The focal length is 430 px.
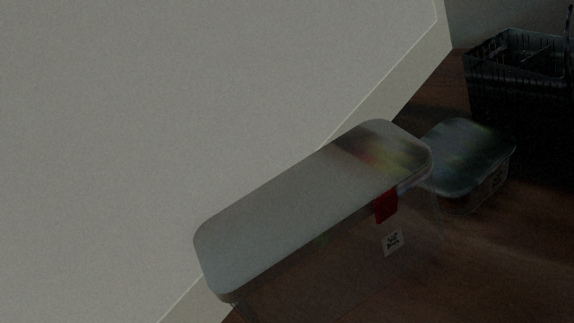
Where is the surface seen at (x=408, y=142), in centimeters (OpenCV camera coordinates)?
(12.4, -2.0, 44.2)

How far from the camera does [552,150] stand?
50.5 cm

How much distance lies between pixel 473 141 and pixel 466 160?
0.034 meters

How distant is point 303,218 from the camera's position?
16.46 inches

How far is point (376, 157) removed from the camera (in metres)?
0.444

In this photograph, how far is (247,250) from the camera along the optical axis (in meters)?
0.415

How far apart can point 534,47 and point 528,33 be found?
0.061 feet

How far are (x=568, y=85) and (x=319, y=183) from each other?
0.264 meters

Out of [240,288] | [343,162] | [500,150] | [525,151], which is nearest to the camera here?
[240,288]

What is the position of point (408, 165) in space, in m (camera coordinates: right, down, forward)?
(0.117, 0.004, 0.416)

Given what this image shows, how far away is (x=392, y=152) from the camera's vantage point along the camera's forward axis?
43.9 cm

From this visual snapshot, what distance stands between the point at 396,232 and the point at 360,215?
0.060m

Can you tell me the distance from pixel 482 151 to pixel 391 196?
6.90 inches

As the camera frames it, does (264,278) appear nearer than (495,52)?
Yes

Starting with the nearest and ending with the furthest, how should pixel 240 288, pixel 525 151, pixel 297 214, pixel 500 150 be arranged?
pixel 240 288 → pixel 297 214 → pixel 500 150 → pixel 525 151

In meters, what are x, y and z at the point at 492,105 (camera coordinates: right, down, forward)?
(0.263, -0.072, 0.551)

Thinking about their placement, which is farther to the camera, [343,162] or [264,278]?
[343,162]

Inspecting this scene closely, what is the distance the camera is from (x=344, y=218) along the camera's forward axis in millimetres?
400

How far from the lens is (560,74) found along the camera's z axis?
523 mm

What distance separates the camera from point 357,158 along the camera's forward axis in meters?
0.454

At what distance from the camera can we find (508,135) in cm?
50.7

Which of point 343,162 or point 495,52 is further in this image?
point 495,52
